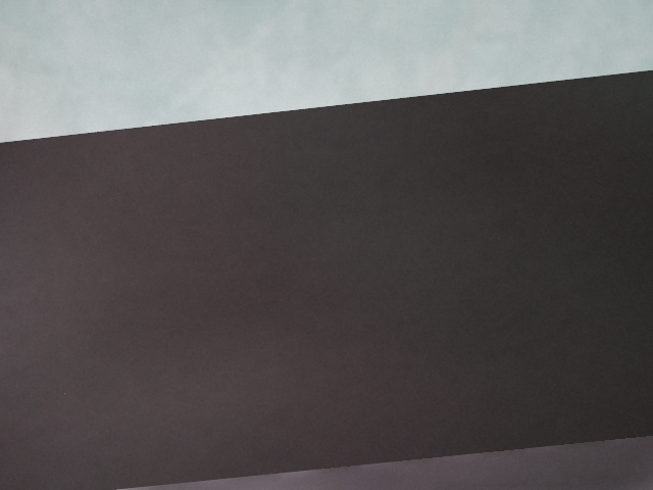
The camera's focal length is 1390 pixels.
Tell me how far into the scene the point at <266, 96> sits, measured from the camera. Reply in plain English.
The depth is 0.858 m.

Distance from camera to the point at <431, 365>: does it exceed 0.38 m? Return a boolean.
True

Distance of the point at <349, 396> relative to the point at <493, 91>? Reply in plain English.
They're about 0.222 m apart.

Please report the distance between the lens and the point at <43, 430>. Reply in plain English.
The camera is 0.777 m from the point at <43, 430>.

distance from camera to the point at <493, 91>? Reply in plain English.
It's 0.863 m away.

